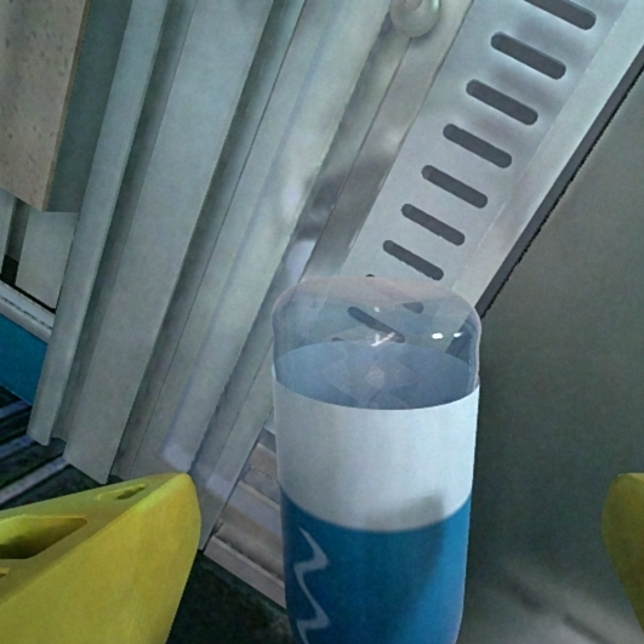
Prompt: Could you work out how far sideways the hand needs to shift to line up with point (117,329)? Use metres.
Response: Left 0.096 m

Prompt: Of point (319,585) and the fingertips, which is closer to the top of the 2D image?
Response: The fingertips

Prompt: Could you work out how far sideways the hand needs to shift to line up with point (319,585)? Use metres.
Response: Left 0.017 m

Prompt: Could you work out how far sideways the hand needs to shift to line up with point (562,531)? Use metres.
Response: Right 0.051 m

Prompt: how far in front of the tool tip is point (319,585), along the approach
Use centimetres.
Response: 0.6 cm

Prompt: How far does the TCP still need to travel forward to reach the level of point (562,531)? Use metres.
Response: 0.036 m

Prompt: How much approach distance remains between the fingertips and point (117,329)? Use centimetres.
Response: 8.6 cm

